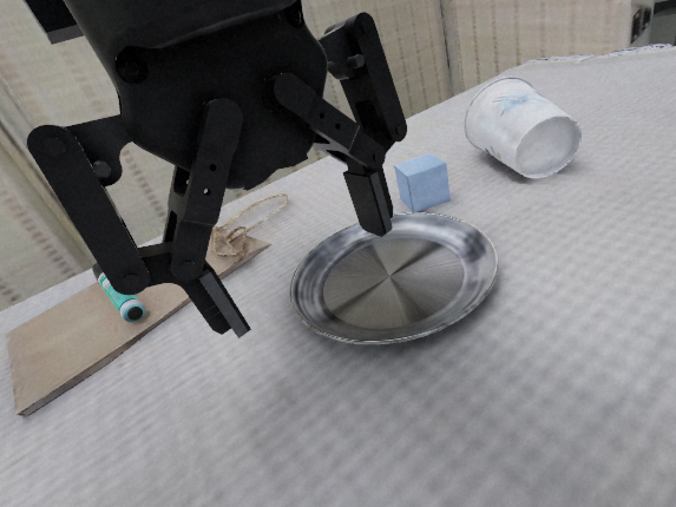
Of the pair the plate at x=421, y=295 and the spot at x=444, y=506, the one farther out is the plate at x=421, y=295.
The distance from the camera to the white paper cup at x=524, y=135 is 26.8 centimeters.
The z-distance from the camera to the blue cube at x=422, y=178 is 28.7 centimeters.
